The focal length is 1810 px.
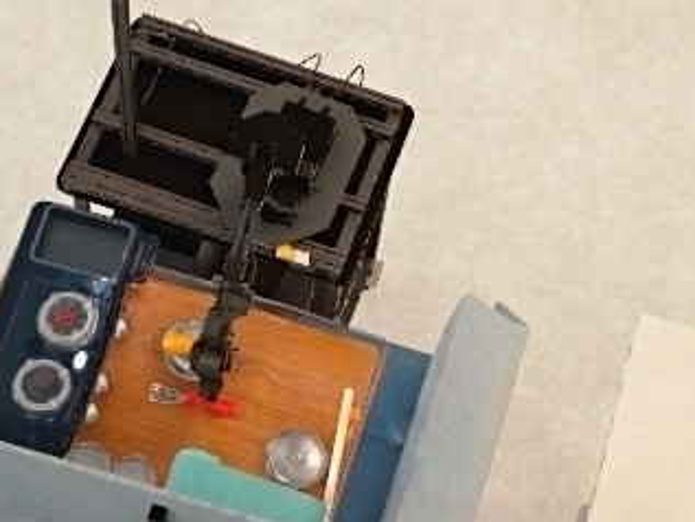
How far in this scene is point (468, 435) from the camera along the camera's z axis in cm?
261.5

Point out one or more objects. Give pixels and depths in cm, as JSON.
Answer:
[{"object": "dark blue toy stove", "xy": [47, 393], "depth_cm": 266.6}, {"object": "silver pot lid", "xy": [303, 463], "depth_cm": 267.4}]

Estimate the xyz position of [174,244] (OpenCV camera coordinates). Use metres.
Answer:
(-0.293, -0.028, 3.080)

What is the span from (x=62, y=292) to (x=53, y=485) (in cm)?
41.0

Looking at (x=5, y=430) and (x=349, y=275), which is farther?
(x=349, y=275)

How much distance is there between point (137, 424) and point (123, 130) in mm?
479

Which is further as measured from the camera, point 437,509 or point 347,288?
point 347,288

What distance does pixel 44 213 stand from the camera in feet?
9.174

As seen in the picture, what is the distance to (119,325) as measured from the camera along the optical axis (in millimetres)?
2735

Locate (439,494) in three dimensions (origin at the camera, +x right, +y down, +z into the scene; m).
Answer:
(0.131, 0.333, 2.583)

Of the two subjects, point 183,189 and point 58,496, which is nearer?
point 58,496

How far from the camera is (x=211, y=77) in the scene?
9.756 ft

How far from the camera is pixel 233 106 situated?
2.992 m

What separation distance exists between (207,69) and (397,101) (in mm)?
317

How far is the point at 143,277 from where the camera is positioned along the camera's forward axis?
9.091ft

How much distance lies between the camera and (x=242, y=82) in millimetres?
2974

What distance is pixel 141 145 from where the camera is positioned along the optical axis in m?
2.946

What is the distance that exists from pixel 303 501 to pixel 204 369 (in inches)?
9.02
